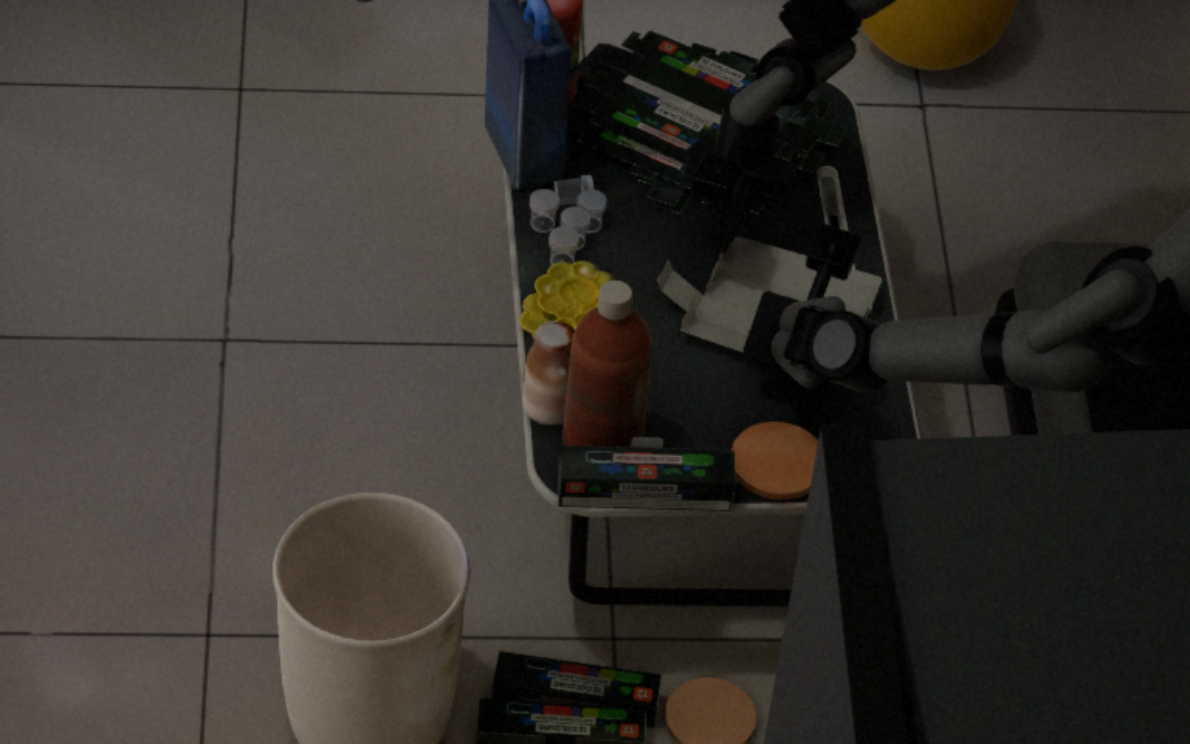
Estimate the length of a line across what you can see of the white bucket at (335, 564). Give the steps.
Physical size ≈ 17.0 cm
Edges: (277, 618), (463, 618)
Size in pixels = 463 - 277 = 186 px
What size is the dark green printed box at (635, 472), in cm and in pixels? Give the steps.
Physical size ≈ 16.3 cm
Edges: (558, 471), (734, 475)
Size in pixels = √((734 - 558)² + (475 - 471)²) = 176 px
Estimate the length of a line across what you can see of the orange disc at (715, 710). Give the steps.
Physical size ≈ 8.9 cm
Edges: (665, 710), (755, 710)
Size in pixels = 755 - 665 = 90 px
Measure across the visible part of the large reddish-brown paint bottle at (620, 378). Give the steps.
Physical size ≈ 7.4 cm
Edges: (569, 373), (649, 381)
Size in pixels = √((649 - 569)² + (381 - 373)²) = 80 px
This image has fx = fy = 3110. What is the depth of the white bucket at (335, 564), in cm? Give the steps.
Distance from the camera = focal length · physical size / size in pixels = 3110 · 17.0 / 186 = 284.2 cm
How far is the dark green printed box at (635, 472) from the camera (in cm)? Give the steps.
Distance from the camera = focal length · physical size / size in pixels = 3110 · 16.3 / 176 = 288.0 cm
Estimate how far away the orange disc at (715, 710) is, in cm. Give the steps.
Distance from the camera = focal length · physical size / size in pixels = 3110 · 8.9 / 90 = 307.5 cm
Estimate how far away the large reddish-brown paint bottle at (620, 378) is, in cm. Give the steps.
Distance from the camera = focal length · physical size / size in pixels = 3110 · 7.4 / 80 = 287.7 cm
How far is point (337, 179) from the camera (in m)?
3.52
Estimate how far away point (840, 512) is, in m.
2.46
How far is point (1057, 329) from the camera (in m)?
2.60
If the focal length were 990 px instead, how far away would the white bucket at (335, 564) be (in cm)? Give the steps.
Distance from the camera = focal length · physical size / size in pixels = 990 · 17.0 / 186 = 90.5 cm
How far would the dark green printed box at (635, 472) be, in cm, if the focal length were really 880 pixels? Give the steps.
Distance from the camera = focal length · physical size / size in pixels = 880 · 16.3 / 176 = 81.5 cm
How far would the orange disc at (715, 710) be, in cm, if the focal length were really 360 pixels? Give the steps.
Distance from the camera = focal length · physical size / size in pixels = 360 · 8.9 / 90 = 35.6 cm
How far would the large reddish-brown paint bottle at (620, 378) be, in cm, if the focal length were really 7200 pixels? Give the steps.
Distance from the camera = focal length · physical size / size in pixels = 7200 · 7.4 / 80 = 666.0 cm
